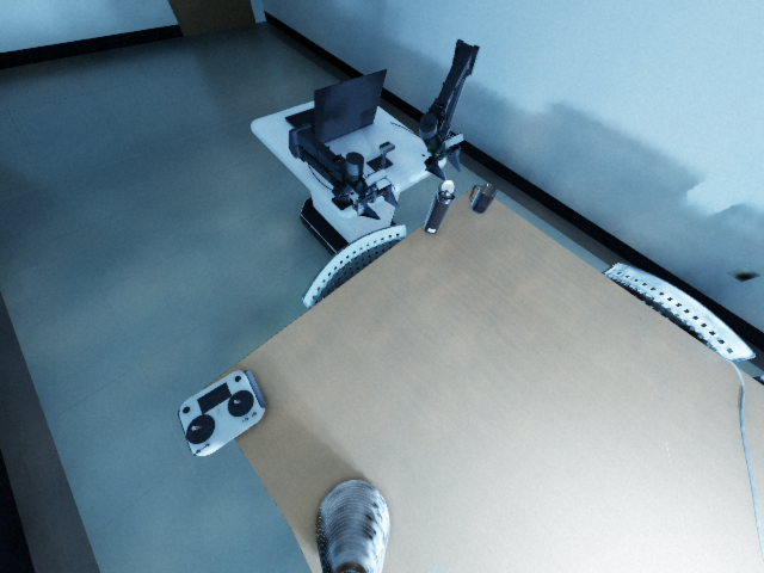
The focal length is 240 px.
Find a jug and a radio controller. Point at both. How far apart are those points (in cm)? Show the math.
Jug: at (350, 518), depth ≈ 45.6 cm
Radio controller: at (235, 404), depth ≈ 60.0 cm
Difference across the image ≈ 34.5 cm
Depth difference = 60.0 − 45.6 = 14.4 cm
Straight-line distance = √(difference across the image² + depth difference²) = √(34.5² + 14.4²) = 37.4 cm
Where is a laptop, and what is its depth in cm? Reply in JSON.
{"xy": [338, 103], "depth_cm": 102.1}
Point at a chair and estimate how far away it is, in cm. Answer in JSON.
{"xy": [688, 303], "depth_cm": 88.2}
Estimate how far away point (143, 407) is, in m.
1.235
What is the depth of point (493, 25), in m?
1.762
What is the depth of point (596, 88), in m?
1.578
